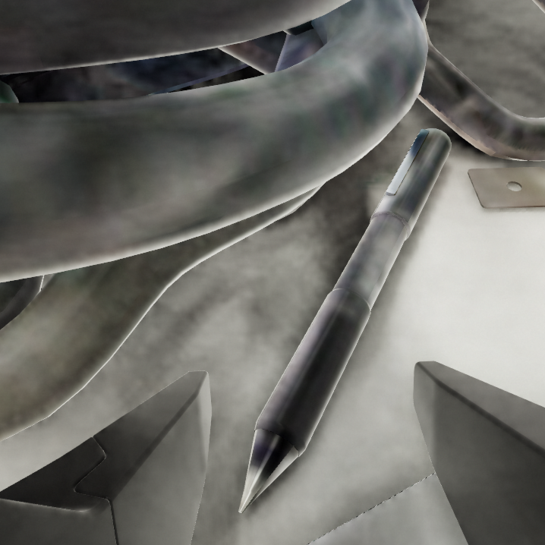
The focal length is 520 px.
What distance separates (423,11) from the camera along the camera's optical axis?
165 millimetres

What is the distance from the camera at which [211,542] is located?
0.11 meters

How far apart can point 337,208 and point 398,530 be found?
10.0 centimetres

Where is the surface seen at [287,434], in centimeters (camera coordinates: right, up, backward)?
(0.3, -3.4, -11.0)

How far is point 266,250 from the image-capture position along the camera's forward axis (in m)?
0.16

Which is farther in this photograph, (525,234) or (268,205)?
(525,234)

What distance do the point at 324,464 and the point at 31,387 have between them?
0.06m

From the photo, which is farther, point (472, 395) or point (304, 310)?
point (304, 310)

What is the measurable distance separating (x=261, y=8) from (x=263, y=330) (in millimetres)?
105

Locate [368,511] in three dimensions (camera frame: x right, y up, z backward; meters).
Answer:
(0.020, -0.050, -0.107)

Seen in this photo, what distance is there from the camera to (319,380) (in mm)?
118

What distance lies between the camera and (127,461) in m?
0.07

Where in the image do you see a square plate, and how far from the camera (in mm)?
(538,193), 172 mm

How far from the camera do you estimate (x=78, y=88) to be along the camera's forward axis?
18.9 centimetres

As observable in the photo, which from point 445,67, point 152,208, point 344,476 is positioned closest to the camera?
point 152,208

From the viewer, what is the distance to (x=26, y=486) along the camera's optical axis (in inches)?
2.43

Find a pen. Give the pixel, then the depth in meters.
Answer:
(375, 260), 0.140 meters

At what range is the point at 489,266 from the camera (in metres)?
0.15

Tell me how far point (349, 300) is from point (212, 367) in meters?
0.04
